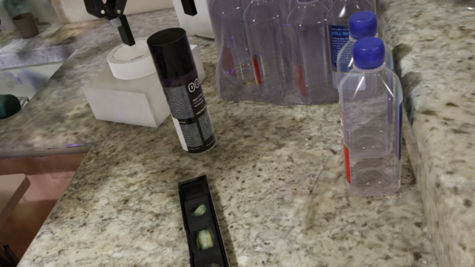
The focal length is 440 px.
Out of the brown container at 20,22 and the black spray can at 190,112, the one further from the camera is the brown container.
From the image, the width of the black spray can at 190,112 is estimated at 5 cm.
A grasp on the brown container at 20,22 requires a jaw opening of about 5 cm.
